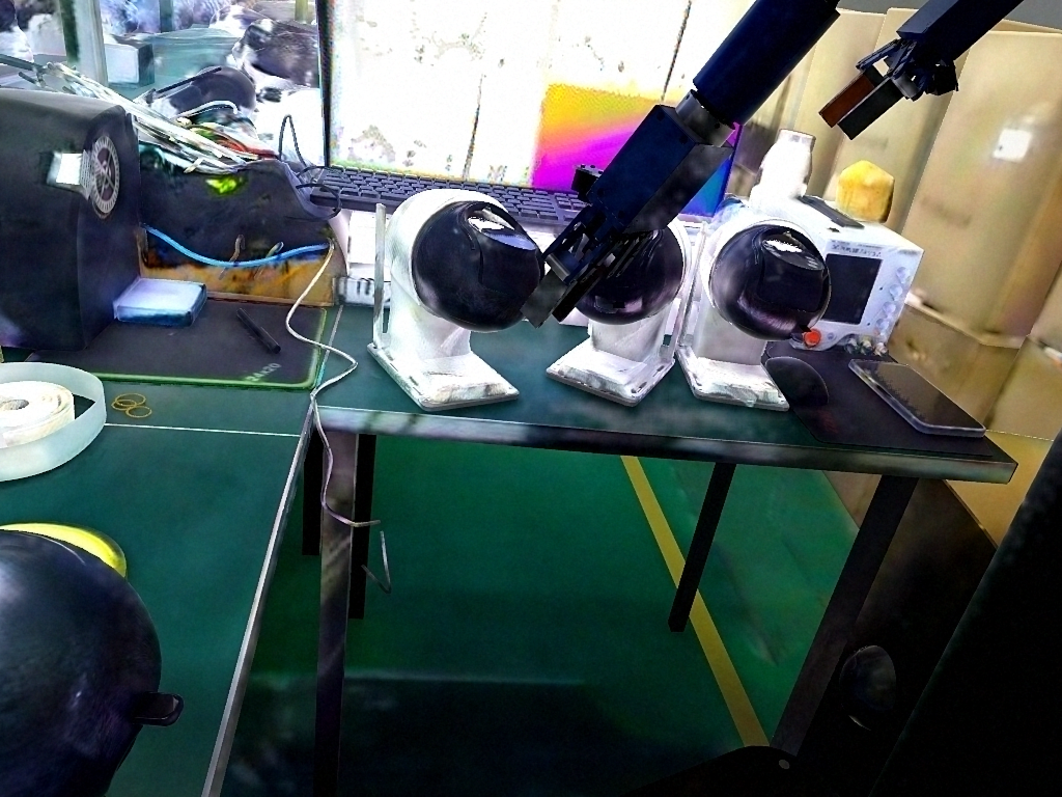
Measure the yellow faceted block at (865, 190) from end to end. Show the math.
Actual size ≈ 7.1 cm
Edge pixels: (860, 219), (870, 163)
Size in the image = √((870 − 860)² + (219 − 163)²) = 57 px
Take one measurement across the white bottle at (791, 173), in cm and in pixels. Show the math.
Actual size ≈ 7.0 cm
Edge pixels: (761, 163), (808, 179)
Size in the image = √((808 − 761)² + (179 − 163)²) = 50 px
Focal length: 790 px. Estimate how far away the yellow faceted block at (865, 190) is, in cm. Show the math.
Depth = focal length × actual size / size in the image = 790 × 7.1 / 57 = 98.4 cm
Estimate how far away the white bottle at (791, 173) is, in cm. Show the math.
Depth = focal length × actual size / size in the image = 790 × 7.0 / 50 = 110.6 cm
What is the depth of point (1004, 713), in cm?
35.3
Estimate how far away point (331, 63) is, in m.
0.96
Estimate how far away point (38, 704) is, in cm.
21.7
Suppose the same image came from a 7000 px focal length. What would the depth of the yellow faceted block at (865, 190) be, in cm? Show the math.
Depth = focal length × actual size / size in the image = 7000 × 7.1 / 57 = 871.9 cm
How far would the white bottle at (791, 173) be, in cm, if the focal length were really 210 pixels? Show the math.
Depth = focal length × actual size / size in the image = 210 × 7.0 / 50 = 29.4 cm
